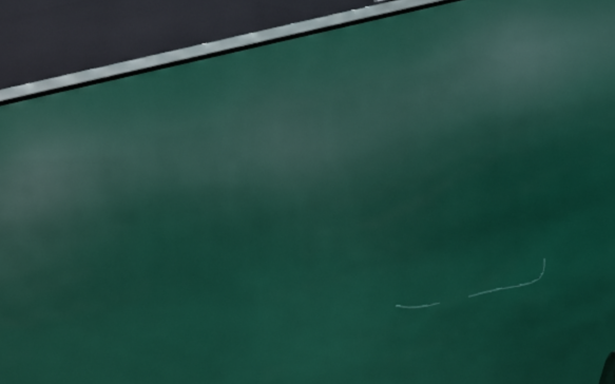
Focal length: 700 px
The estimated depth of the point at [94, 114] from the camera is 201 millimetres.
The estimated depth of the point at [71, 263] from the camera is 208 millimetres.
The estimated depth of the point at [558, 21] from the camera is 219 millimetres.
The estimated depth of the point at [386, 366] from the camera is 232 millimetres.
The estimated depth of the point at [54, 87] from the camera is 197 millimetres.
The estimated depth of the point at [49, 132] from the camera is 200 millimetres.
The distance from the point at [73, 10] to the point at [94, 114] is 30 millimetres.
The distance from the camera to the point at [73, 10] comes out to 196 millimetres.
